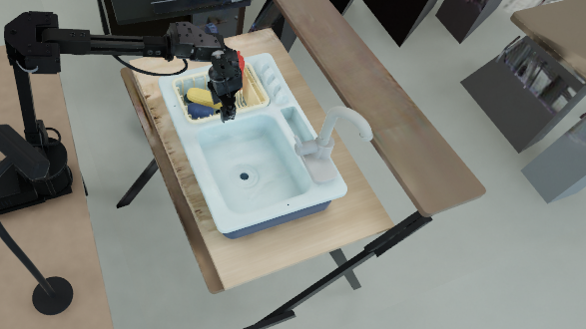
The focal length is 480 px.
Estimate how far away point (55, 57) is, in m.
0.67
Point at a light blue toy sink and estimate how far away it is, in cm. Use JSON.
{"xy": [285, 169], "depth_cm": 99.4}
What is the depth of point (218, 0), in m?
1.40
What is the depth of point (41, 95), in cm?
110.4
